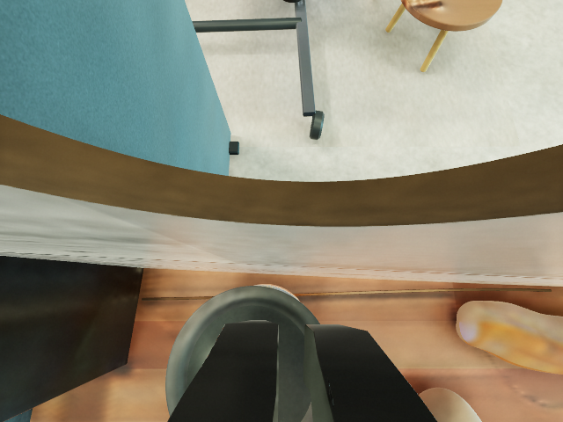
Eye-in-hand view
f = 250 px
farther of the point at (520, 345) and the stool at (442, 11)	The stool at (442, 11)
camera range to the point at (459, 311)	7 inches
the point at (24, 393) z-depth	4 inches
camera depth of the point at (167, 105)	14 inches
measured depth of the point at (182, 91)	17 inches
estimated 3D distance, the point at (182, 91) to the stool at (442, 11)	30 inches
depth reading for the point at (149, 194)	1 inch
